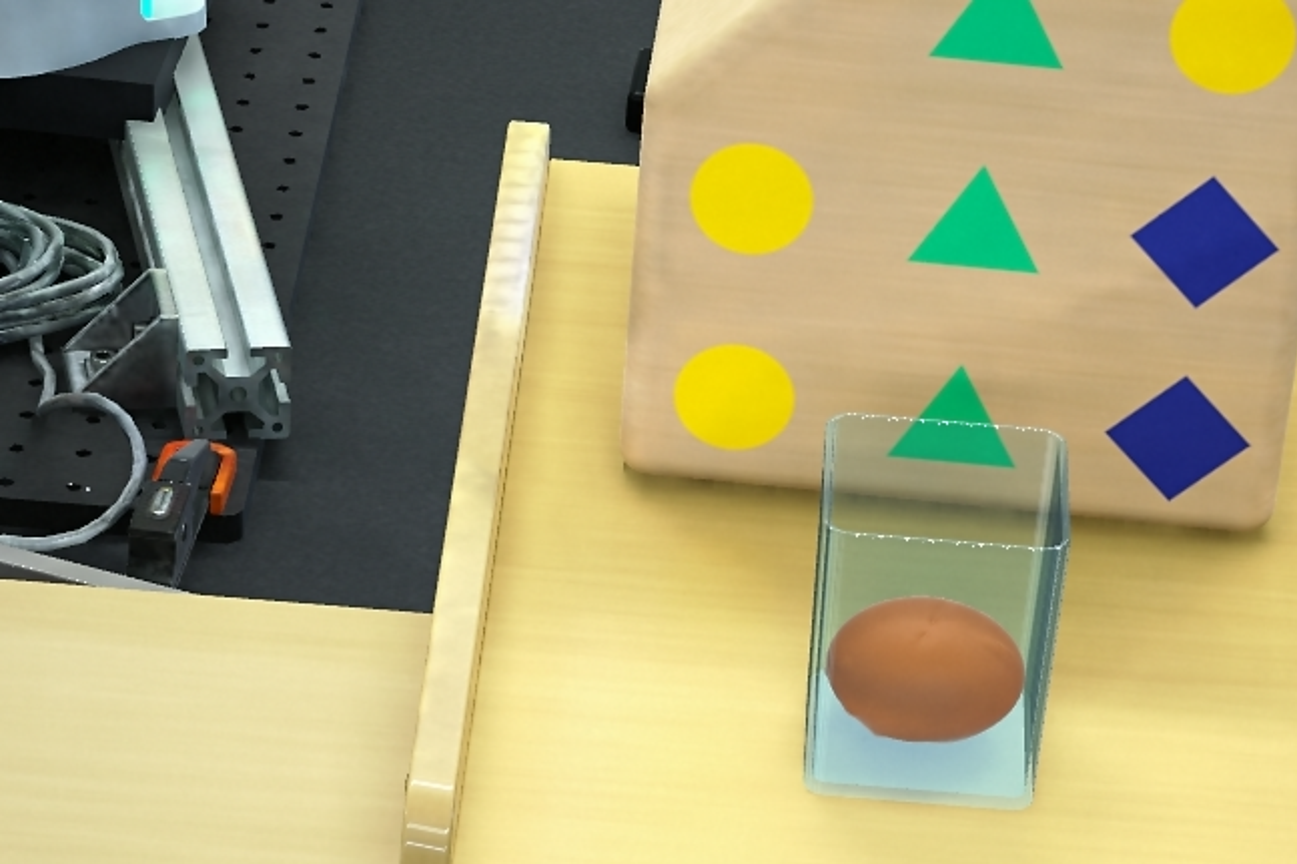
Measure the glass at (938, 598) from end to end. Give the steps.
Real size ≈ 9.6 cm
Edge pixels: (922, 803), (953, 421)
Size in the image = sqrt((953 - 922)^2 + (803 - 421)^2) = 383 px
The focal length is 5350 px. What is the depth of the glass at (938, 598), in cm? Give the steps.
Distance = focal length * real size / size in the image = 5350 * 9.6 / 383 = 134.1 cm
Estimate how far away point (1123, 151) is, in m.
1.38
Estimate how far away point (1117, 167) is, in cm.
138.5
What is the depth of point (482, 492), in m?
1.40
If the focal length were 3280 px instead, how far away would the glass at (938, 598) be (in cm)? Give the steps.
Distance = focal length * real size / size in the image = 3280 * 9.6 / 383 = 82.2 cm
